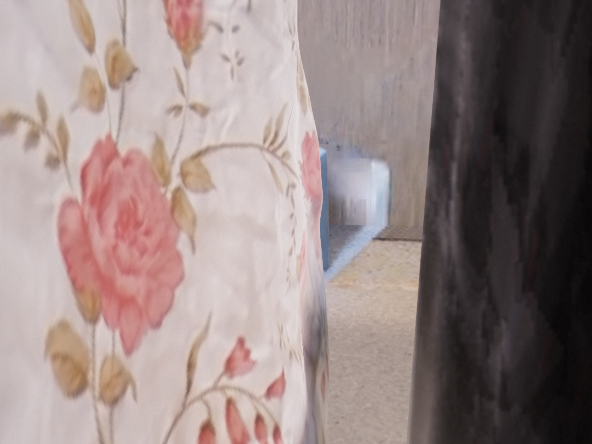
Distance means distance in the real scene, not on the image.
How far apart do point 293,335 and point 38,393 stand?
9.28 inches

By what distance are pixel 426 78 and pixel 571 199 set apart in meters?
1.719

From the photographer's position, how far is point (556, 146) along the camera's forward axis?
18.6 cm

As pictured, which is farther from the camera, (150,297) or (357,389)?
(357,389)

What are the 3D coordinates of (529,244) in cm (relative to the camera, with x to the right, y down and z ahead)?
(7.8, 0.8, 21.9)

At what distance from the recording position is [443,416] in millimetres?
419

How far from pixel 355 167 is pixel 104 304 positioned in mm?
1794

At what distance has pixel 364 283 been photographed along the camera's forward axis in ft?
6.111

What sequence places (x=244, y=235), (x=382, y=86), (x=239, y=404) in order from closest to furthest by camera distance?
1. (x=239, y=404)
2. (x=244, y=235)
3. (x=382, y=86)

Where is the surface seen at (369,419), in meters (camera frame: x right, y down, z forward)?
(0.164, 0.443, 1.463)

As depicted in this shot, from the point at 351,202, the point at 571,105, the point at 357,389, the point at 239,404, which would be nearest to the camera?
the point at 571,105

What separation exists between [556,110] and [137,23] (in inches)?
6.76

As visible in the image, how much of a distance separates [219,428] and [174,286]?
70 millimetres

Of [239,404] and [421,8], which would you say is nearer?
[239,404]

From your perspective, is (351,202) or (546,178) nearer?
(546,178)

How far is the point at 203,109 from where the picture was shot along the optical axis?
0.323 meters

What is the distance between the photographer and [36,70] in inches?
7.69

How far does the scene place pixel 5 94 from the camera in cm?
18.1

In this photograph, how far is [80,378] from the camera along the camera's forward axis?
0.207 meters

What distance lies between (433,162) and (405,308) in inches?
53.23

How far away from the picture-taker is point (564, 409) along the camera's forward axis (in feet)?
0.588

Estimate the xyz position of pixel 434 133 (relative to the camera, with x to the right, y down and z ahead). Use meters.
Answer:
(0.095, -0.061, 0.448)

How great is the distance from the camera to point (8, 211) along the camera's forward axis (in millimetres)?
174
